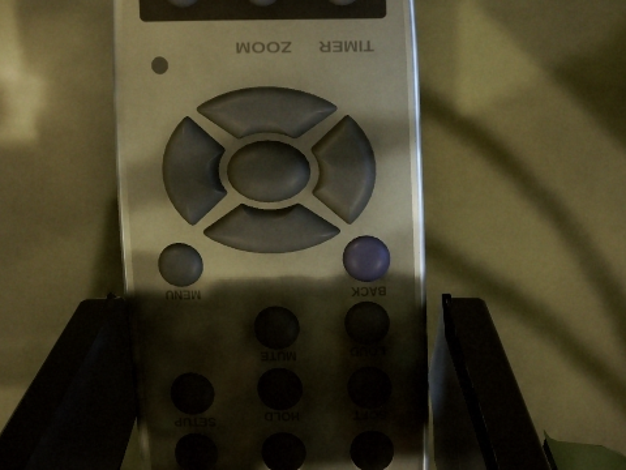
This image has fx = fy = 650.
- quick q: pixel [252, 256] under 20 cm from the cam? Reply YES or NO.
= YES.
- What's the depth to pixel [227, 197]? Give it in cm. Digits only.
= 9.7
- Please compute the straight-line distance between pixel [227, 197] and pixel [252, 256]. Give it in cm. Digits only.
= 1.0
